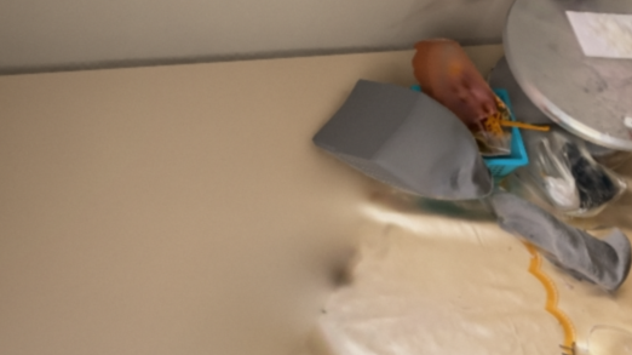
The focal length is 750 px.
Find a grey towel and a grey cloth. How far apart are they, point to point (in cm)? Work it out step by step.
Grey towel: pixel (610, 247), depth ~ 112.3 cm
Grey cloth: pixel (401, 130), depth ~ 107.7 cm
Offset in the image plane ~ 36.3 cm
Depth offset = 112.3 - 107.7 = 4.6 cm
Distance = sqrt(offset in the image plane**2 + depth offset**2) = sqrt(36.3**2 + 4.6**2) = 36.6 cm
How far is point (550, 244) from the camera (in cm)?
112.7
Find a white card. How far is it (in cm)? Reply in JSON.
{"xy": [596, 38], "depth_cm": 118.3}
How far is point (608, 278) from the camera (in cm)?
110.7
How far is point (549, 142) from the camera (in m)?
1.170
